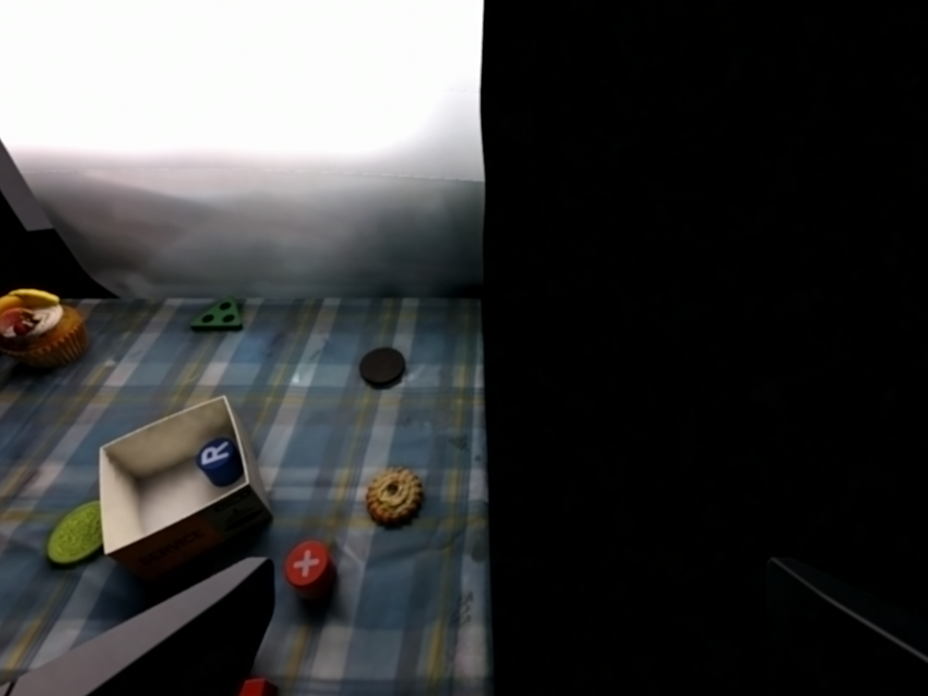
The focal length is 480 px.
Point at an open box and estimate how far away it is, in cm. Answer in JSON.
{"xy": [188, 520], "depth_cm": 32.1}
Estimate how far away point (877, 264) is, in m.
0.45
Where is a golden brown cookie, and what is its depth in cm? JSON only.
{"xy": [389, 498], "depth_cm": 37.3}
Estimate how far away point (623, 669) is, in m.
0.88
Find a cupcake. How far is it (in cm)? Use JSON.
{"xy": [52, 325], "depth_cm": 45.4}
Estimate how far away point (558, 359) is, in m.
0.88
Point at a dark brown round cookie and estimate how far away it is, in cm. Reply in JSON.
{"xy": [380, 366], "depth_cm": 47.3}
